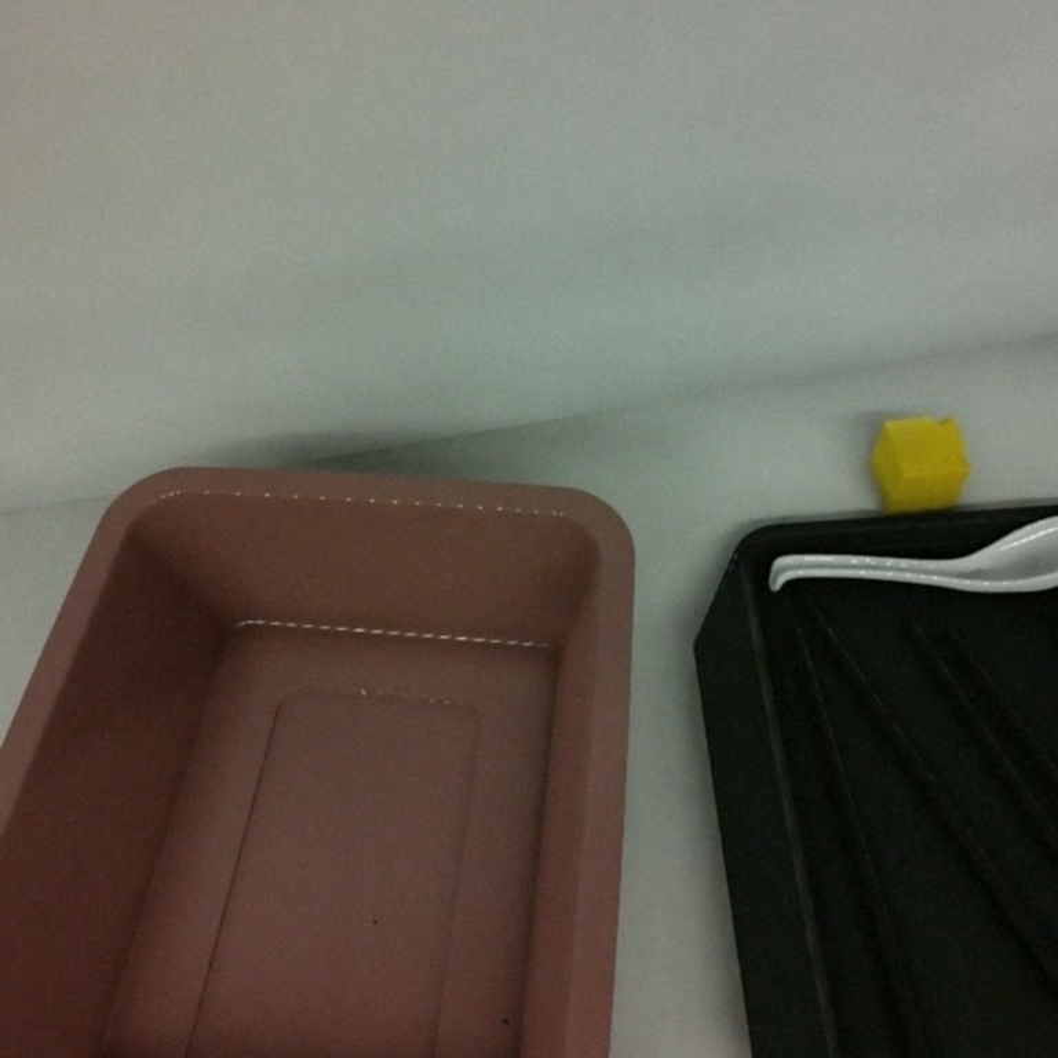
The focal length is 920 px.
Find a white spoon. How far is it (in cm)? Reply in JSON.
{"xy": [1039, 565], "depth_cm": 43.8}
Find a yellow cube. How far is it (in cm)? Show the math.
Location: (912, 482)
Opposite edges: (872, 468), (966, 460)
Apparent size = √((966 − 872)² + (468 − 460)²) = 94 px
Actual size ≈ 4.7 cm
Distance = focal length × actual size / apparent size = 920 × 4.7 / 94 = 46.0 cm
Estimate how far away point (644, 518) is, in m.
0.476
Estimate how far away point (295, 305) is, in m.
0.414
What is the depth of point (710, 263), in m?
0.434
